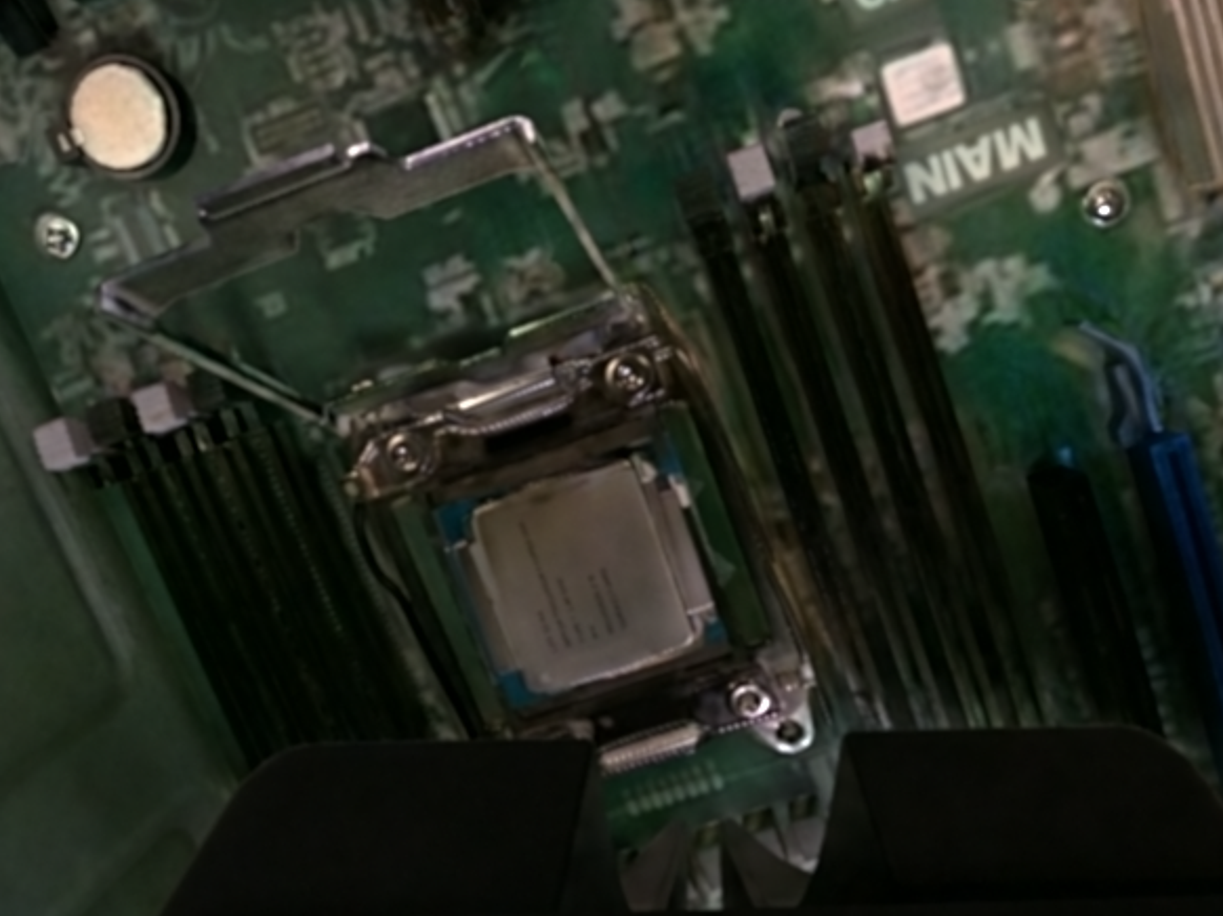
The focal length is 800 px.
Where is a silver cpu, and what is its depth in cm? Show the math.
Position in the image: (566, 583)
Edges: (547, 471), (614, 674)
Apparent span = √((614 − 547)² + (674 − 471)²) = 214 px
Real span ≈ 4.4 cm
Distance from the camera = focal length × real span ÷ apparent span = 800 × 4.4 ÷ 214 = 16.4 cm
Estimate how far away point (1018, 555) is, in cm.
16.5
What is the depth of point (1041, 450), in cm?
16.2
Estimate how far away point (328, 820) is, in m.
0.041
